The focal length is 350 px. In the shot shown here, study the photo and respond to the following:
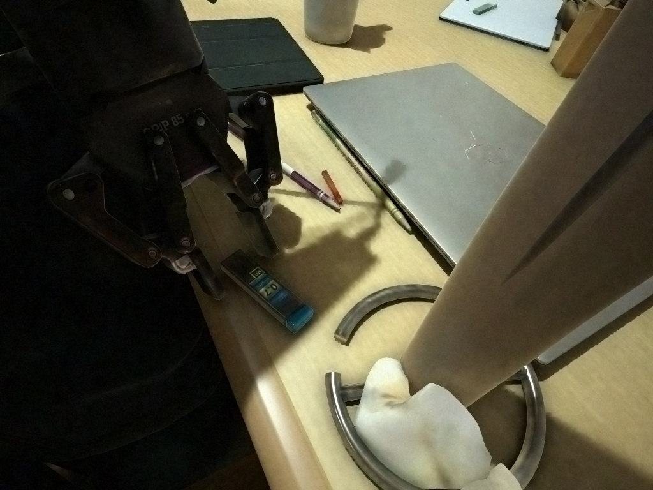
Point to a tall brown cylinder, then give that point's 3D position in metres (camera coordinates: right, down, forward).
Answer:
(538, 302), at (0.069, 0.019, 0.115)

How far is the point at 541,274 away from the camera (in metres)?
0.108

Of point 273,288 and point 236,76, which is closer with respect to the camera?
point 273,288

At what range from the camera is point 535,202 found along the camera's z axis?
101 mm

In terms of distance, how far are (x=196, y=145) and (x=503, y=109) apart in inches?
14.15

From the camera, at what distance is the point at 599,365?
0.795ft

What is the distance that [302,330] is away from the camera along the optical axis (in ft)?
0.774

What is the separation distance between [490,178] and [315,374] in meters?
0.237

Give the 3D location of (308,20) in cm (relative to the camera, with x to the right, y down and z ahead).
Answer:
(-2.5, -31.6, 49.8)

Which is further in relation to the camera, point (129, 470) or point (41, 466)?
point (129, 470)

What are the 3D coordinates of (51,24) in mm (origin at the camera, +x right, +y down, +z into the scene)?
(-112, -90, 144)

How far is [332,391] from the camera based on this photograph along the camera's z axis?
8.04 inches

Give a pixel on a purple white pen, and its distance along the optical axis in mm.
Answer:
(319,194), 310 mm

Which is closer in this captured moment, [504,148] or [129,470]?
[504,148]

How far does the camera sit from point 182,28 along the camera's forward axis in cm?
17.2

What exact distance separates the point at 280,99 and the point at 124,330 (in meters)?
0.292

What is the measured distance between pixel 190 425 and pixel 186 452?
3.0 cm

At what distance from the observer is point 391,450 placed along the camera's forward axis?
18.3cm

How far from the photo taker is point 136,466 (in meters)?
0.439
